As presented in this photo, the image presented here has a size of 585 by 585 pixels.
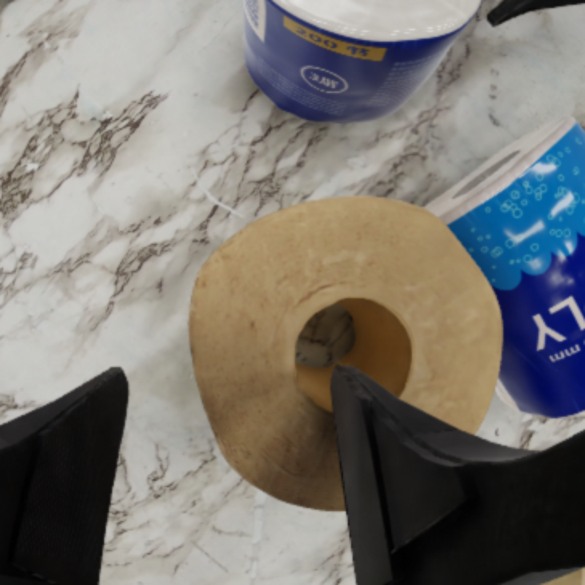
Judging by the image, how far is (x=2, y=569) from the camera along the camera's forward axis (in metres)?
0.059

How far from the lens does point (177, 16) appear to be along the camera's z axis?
0.252 meters

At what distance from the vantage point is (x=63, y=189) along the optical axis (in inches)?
9.72

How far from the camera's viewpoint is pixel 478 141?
26.4 cm

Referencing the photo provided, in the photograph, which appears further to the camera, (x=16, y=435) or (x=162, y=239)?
(x=162, y=239)

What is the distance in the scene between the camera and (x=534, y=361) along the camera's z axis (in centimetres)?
18.2

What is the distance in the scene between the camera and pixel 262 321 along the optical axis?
0.150m

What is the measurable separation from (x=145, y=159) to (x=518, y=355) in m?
0.219

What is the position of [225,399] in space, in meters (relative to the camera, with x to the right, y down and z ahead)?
(-0.022, 0.035, 0.149)

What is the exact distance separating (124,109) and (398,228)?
18.7 centimetres

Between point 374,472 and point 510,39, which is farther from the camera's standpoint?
point 510,39

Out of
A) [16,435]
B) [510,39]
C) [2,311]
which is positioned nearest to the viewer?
[16,435]

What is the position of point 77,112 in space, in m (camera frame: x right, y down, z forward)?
(-0.127, -0.114, 0.247)

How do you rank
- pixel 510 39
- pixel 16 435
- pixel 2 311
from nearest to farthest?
pixel 16 435, pixel 2 311, pixel 510 39

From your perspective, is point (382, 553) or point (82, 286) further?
point (82, 286)

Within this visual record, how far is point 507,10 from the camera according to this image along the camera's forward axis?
183 mm

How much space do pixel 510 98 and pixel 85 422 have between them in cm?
30.2

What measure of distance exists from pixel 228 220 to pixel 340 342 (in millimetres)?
92

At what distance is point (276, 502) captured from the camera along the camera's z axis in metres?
0.256

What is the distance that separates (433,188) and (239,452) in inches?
7.54

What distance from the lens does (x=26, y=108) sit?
0.245 meters

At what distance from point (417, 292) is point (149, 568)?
242 millimetres

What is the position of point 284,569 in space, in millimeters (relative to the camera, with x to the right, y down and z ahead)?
(-2, 175, 256)
